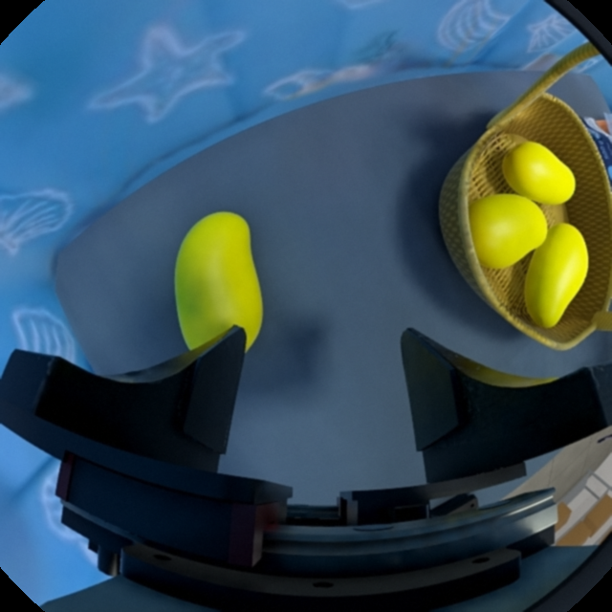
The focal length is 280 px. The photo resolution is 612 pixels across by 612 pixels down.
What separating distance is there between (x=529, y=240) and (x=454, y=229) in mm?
82

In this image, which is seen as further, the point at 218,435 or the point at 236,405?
the point at 236,405

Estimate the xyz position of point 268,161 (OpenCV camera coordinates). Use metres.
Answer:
(-0.032, -0.123, 0.213)

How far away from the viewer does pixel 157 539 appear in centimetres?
2.1

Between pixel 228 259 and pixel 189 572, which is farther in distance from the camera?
pixel 228 259

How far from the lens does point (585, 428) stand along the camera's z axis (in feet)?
0.090

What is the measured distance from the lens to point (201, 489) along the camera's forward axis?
25 millimetres

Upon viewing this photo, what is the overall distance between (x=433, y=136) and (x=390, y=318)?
18.4 cm

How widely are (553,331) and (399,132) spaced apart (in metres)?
0.255

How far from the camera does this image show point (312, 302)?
0.235 m

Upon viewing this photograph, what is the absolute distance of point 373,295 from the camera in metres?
0.237

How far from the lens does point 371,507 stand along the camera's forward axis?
6.0 cm

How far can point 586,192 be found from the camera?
187 millimetres

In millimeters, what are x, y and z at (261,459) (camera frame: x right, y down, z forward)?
(-47, 163, 261)

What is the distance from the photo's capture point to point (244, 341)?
0.149 meters

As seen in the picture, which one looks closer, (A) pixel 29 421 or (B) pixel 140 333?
(A) pixel 29 421

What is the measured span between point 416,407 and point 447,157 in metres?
0.233
